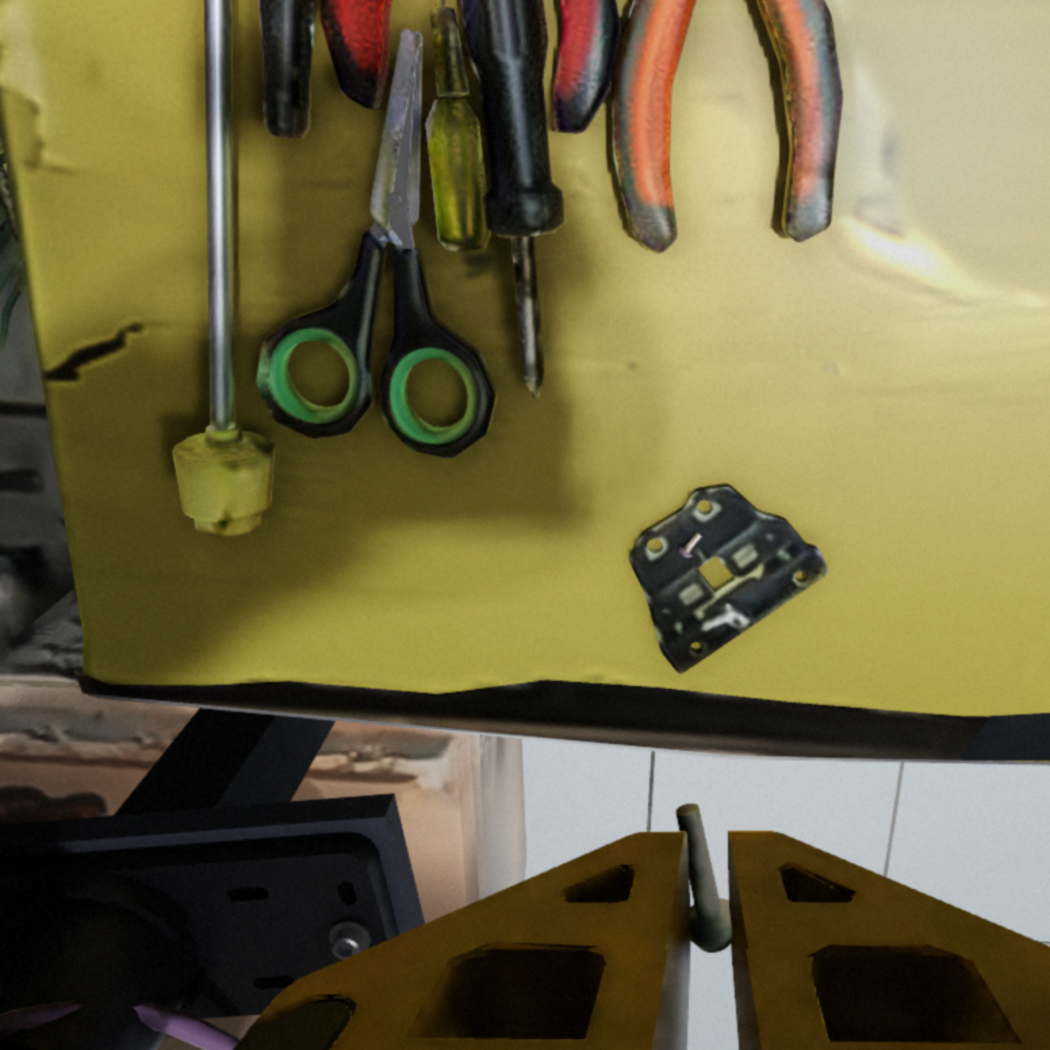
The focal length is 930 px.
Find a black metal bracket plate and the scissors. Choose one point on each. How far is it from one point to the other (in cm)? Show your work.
Black metal bracket plate: at (770, 554), depth ≈ 30.5 cm
Scissors: at (414, 295), depth ≈ 27.7 cm
Offset in the image plane ≈ 13.6 cm
Depth offset = 30.5 - 27.7 = 2.8 cm
Total distance = sqrt(offset in the image plane^2 + depth offset^2) = sqrt(13.6^2 + 2.8^2) = 13.9 cm
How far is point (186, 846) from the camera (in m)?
0.332
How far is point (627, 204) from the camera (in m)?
0.262
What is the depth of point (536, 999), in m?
0.068
